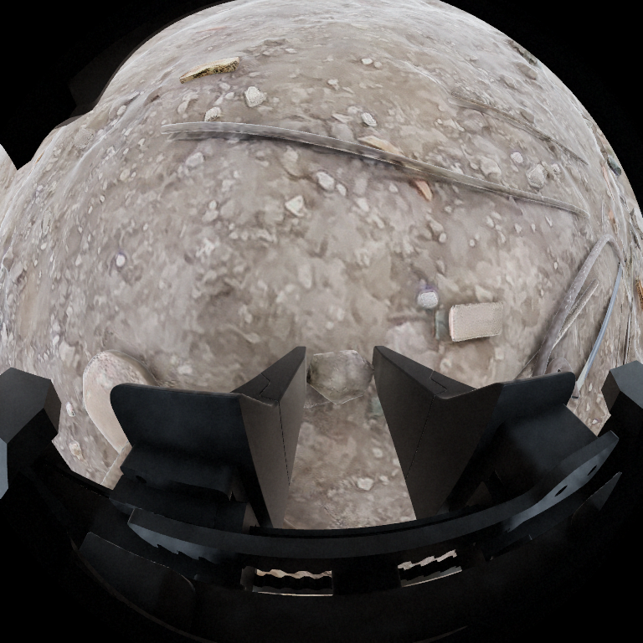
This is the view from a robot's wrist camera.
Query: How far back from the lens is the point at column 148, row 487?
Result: 0.034 m.
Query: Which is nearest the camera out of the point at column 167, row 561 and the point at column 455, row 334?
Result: The point at column 167, row 561.
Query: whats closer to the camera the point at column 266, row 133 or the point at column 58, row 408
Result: The point at column 58, row 408.
